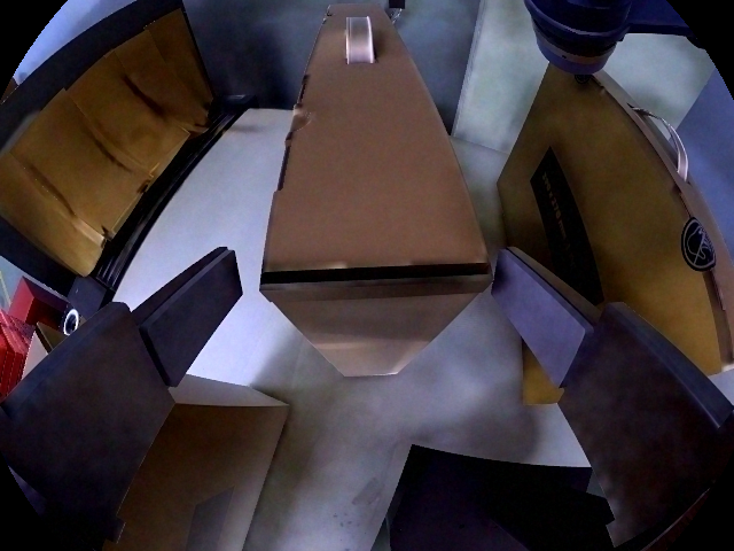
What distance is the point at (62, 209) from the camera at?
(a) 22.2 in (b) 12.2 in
(b)
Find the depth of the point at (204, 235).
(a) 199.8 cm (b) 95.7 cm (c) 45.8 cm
(c)
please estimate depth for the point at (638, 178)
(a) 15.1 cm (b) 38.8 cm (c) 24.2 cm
(a)
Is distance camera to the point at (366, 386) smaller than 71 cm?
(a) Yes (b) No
(a)
